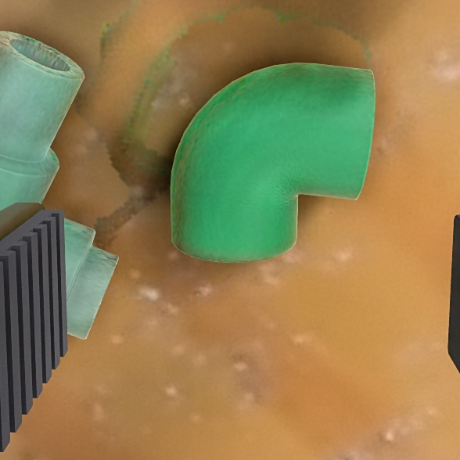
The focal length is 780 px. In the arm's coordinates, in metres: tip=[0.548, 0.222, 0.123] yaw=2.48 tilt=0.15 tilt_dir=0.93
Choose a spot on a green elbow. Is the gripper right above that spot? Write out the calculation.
Green elbow: pixel (295, 146)
Where the gripper would land: (260, 179)
Offset right in the picture ≈ 0.006 m
Offset up in the picture ≈ 0.006 m
Picture right, in the arm's axes = (cos(yaw), sin(yaw)) = (cos(2.48), sin(2.48)) = (-0.789, 0.614)
Picture up, in the arm's axes = (-sin(yaw), cos(yaw)) = (-0.614, -0.789)
Move = offset right × picture right + offset up × picture up = 0.006 × (-0.789, 0.614) + 0.006 × (-0.614, -0.789) = (-0.008, -0.001) m
Goal = tip + move = (0.548, 0.222) + (-0.008, -0.001) = (0.540, 0.221) m
Length of the move = √((-0.008)² + (-0.001)²) = 0.008 m
Lined up (within 0.02 m)? 0.008 < 0.02, so yes
